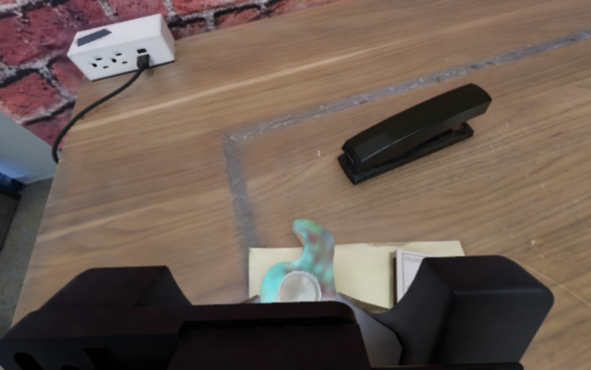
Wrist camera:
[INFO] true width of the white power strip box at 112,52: 3.2 inches.
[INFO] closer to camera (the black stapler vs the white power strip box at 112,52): The black stapler.
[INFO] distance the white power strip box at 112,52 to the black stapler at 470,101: 18.9 inches.
